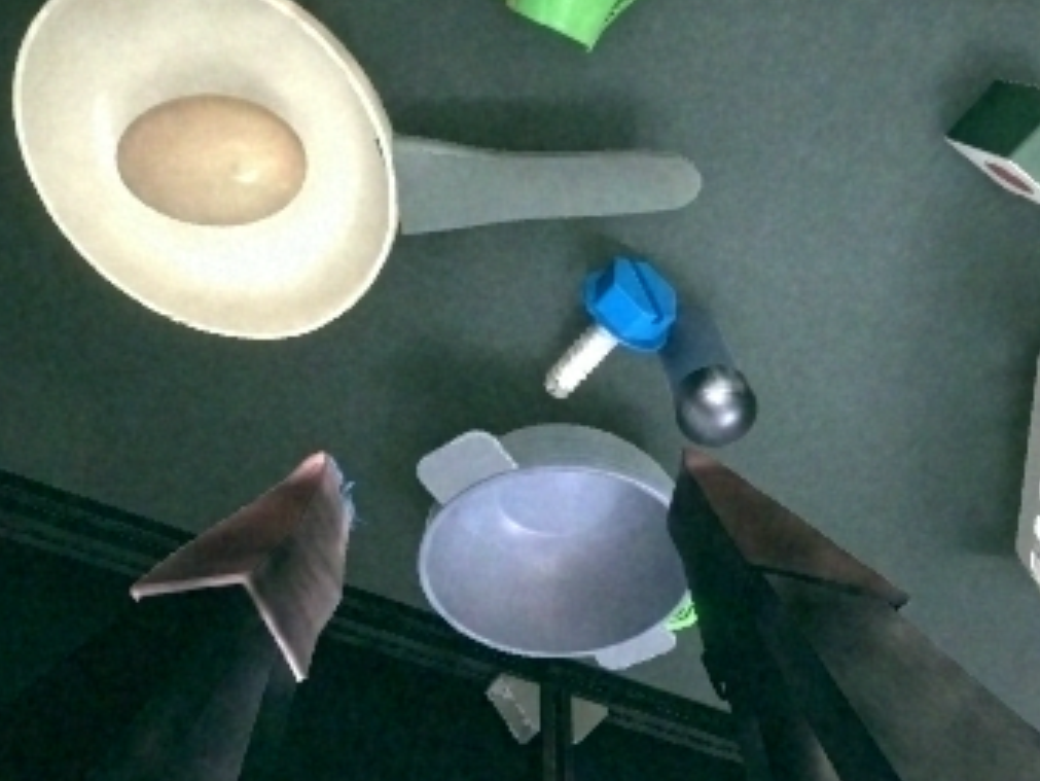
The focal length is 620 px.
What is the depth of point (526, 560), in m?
0.319
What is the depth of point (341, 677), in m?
0.332
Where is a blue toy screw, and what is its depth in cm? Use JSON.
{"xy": [615, 300], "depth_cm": 21.8}
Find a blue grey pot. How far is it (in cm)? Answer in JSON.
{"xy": [603, 578], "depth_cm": 31.4}
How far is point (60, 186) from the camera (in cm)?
20.6
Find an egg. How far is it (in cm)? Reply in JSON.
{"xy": [180, 137], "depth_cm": 18.1}
